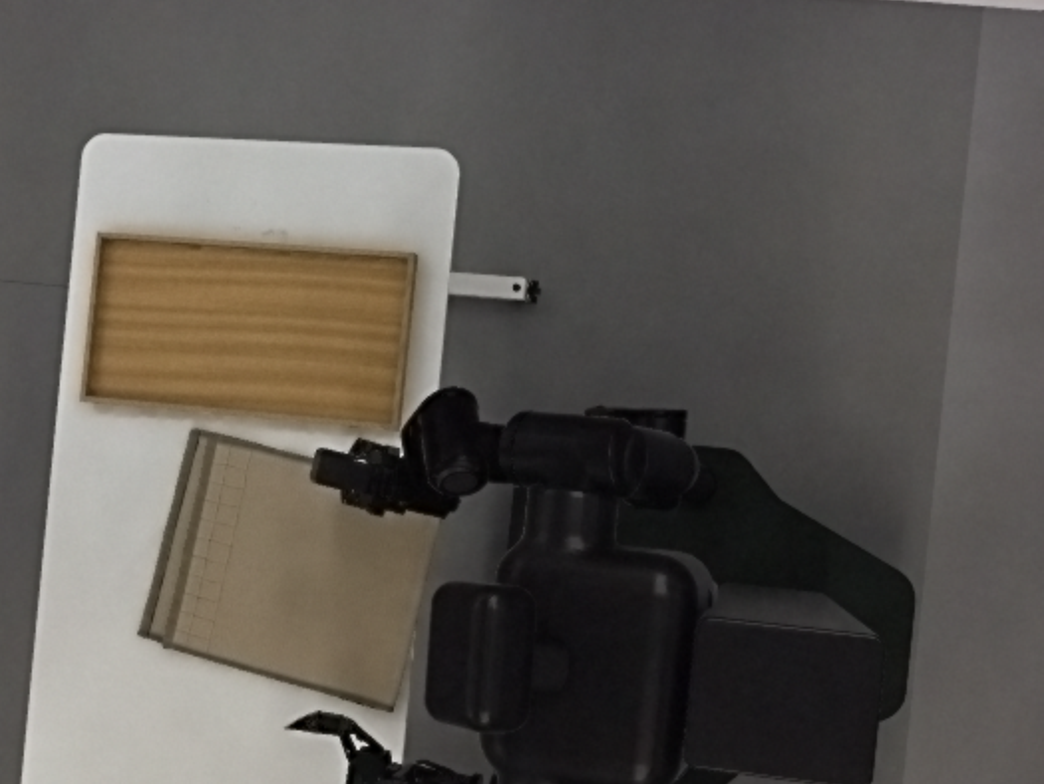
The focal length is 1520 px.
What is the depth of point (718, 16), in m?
2.917
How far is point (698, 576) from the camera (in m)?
1.631
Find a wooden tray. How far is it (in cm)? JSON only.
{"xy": [265, 337], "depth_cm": 227.9}
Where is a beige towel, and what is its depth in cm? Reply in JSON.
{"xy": [237, 591], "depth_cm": 227.8}
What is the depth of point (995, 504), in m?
2.789
